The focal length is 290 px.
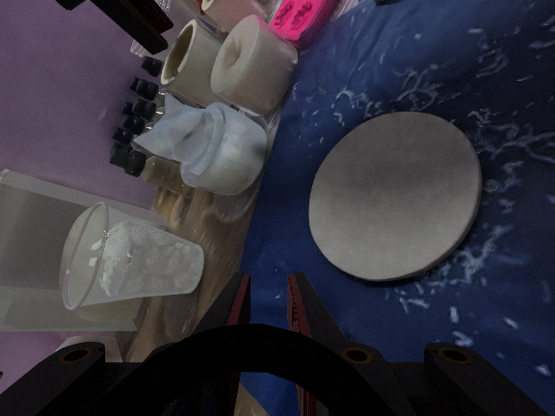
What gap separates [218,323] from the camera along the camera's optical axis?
0.082 m

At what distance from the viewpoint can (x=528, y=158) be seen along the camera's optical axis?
128 mm

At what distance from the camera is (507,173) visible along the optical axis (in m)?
0.132

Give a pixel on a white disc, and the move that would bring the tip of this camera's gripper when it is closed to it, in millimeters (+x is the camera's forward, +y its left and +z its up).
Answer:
[385, 168], offset (34, -67, 66)

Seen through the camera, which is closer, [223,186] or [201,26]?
[223,186]

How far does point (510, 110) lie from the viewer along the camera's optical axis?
13.8 cm

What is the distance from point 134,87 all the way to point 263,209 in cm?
30.9

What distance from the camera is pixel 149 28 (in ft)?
0.904

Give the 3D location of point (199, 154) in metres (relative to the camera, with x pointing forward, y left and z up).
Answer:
(0.255, 0.070, 0.048)

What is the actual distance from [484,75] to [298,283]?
0.144 meters

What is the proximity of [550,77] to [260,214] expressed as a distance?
19.5 centimetres

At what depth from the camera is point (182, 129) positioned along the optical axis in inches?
10.29

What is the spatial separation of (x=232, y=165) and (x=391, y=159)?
13.5 cm

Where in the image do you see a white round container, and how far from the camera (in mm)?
[216,157], 242 mm

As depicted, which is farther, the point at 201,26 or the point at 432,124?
the point at 201,26

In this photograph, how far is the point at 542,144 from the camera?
12.6cm

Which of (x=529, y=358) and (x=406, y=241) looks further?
(x=406, y=241)

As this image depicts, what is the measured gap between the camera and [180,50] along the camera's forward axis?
1.170 feet

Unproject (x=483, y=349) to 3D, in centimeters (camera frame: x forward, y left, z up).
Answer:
(12.1, -8.6, -5.9)

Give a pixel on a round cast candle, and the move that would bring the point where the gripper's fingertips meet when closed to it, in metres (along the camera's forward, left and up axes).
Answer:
(238, 66), offset (0.119, 0.031, 0.168)
